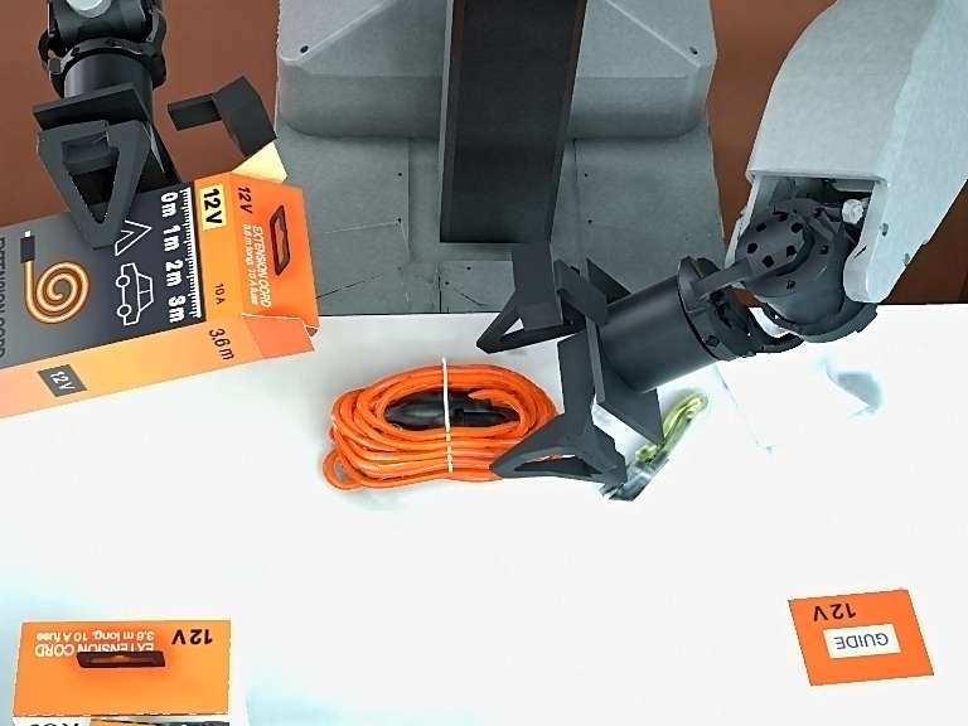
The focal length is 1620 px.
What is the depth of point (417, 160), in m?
1.845
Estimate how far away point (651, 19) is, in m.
1.742
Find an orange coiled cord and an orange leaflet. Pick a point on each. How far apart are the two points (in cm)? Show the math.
Orange coiled cord: pixel (468, 434), depth: about 101.3 cm
Orange leaflet: pixel (870, 634), depth: about 97.3 cm
Offset in the image plane: about 26.5 cm
Depth offset = 101.3 - 97.3 = 4.0 cm
Straight-line distance = sqrt(offset in the image plane^2 + depth offset^2) = sqrt(26.5^2 + 4.0^2) = 26.8 cm
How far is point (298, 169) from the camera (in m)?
1.839
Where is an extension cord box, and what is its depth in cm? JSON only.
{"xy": [27, 318], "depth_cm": 95.0}
